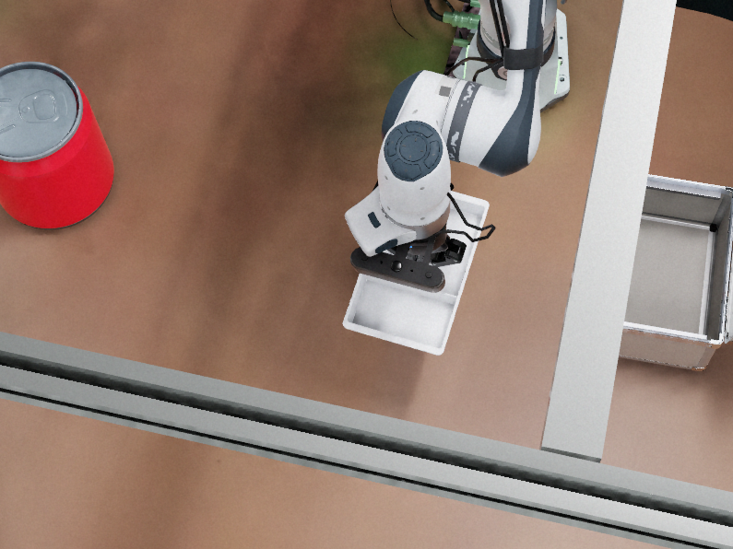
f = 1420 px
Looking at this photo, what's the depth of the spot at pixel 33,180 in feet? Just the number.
6.7
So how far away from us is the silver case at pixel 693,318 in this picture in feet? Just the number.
6.9
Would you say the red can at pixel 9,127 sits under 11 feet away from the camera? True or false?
true
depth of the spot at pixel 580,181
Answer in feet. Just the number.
7.2
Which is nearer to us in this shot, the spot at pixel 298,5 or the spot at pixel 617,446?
spot at pixel 617,446
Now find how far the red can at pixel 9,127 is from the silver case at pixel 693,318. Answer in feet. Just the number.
3.4
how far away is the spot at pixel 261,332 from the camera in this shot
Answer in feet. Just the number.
6.9
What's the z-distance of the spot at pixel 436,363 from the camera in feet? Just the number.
6.8
